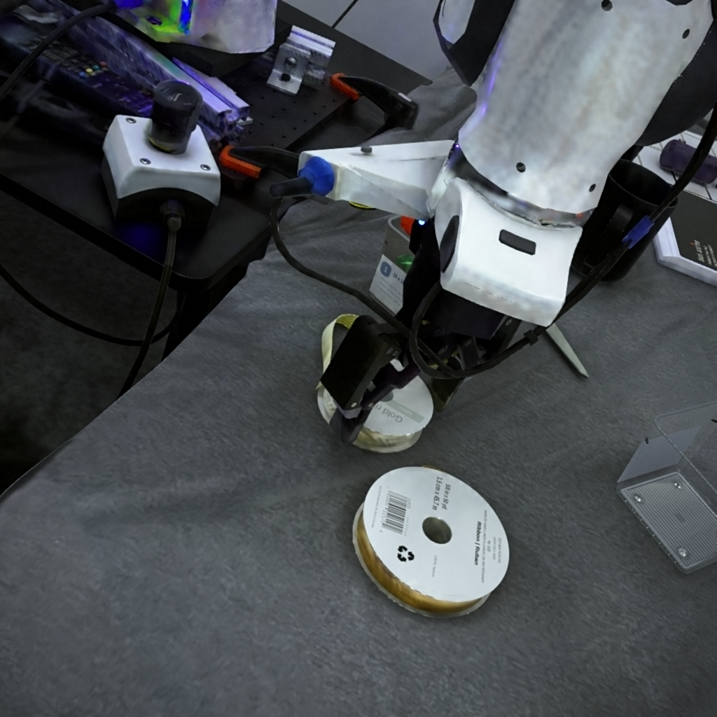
Operator: Work out whether the emergency stop box @ [150, 157] or the point at [458, 524] is the more distant one.
Robot: emergency stop box @ [150, 157]
Operator: Work out how far the emergency stop box @ [150, 157] is from the large white ribbon spool @ [386, 518]. (in m) Roughly is fine.
Robot: 0.34
Operator: What's the depth of the large white ribbon spool @ [386, 518] in this frame (m)? Roughly is fine.
Robot: 0.55
Operator: Please identify which of the point at [208, 13] and the point at [426, 96] is nearest the camera.
Robot: point at [208, 13]
